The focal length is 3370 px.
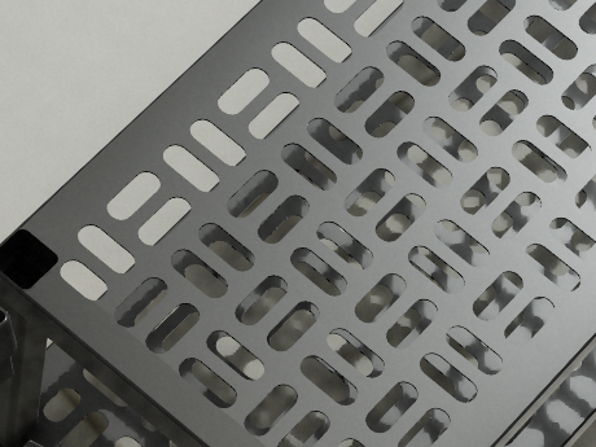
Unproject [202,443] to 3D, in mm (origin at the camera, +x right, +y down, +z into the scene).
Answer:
(-40, 94, 1437)

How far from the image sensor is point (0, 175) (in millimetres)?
1743

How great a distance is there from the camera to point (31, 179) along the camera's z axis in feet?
5.723

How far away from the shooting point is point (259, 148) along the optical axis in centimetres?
150.9

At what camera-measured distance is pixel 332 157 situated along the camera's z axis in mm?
1512

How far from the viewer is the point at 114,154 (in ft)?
4.914

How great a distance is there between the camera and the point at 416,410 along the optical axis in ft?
4.784

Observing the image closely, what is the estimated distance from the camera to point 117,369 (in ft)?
4.751

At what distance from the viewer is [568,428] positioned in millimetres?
1658

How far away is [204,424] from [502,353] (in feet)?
0.451

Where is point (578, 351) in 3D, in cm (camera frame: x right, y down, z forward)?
(12.4, 5.7, 148.2)

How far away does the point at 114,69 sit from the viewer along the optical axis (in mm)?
1779

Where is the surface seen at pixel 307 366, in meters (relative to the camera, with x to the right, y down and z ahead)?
(0.005, 0.072, 1.714)
